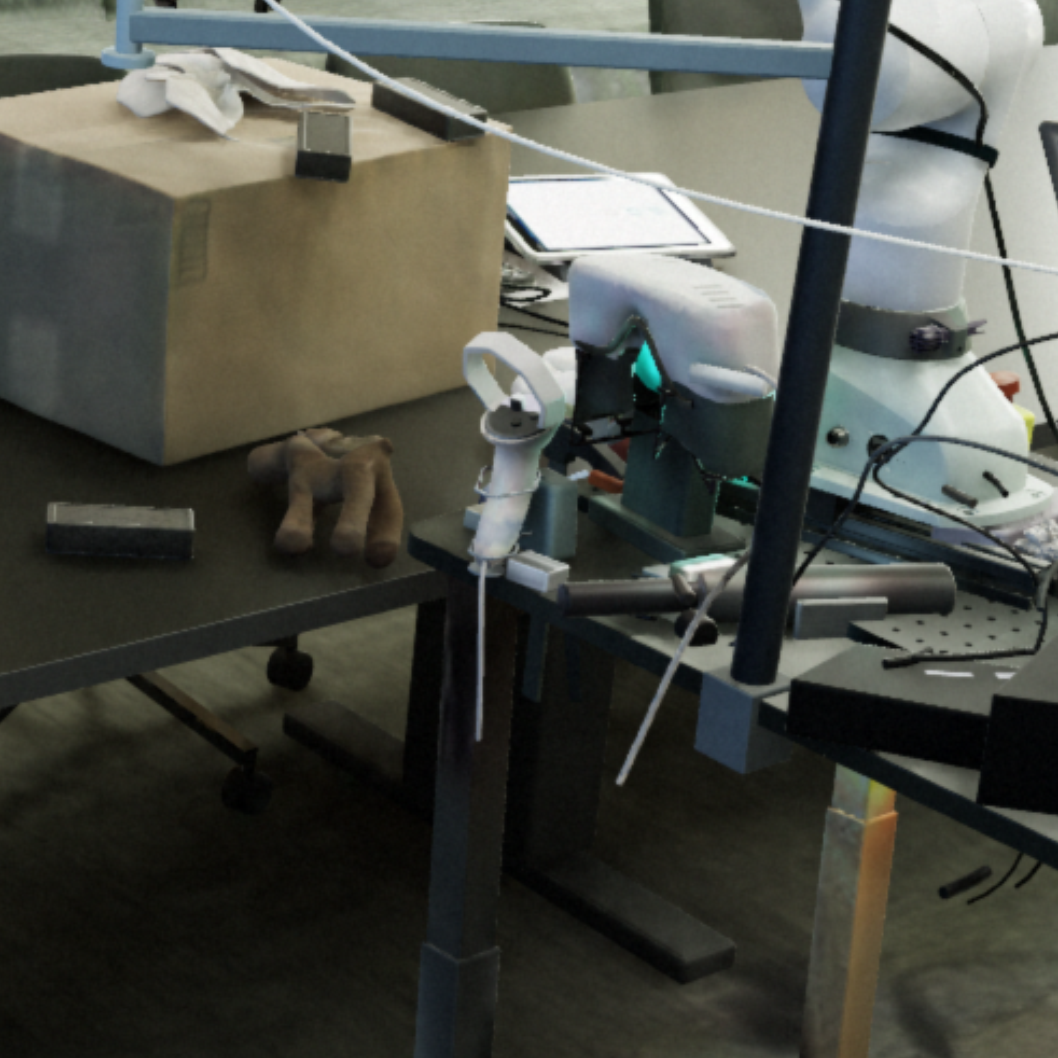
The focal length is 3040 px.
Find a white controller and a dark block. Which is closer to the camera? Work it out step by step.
White controller: pixel (539, 406), depth ~ 227.2 cm
Dark block: pixel (104, 535), depth ~ 260.7 cm
Depths: 227.2 < 260.7
Closer to the camera: white controller
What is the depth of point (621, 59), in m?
1.974
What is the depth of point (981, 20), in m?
2.277
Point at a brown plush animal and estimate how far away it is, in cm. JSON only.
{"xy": [350, 472], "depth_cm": 263.8}
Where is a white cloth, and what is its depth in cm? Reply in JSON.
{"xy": [188, 78], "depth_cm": 296.5}
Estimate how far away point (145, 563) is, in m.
2.612
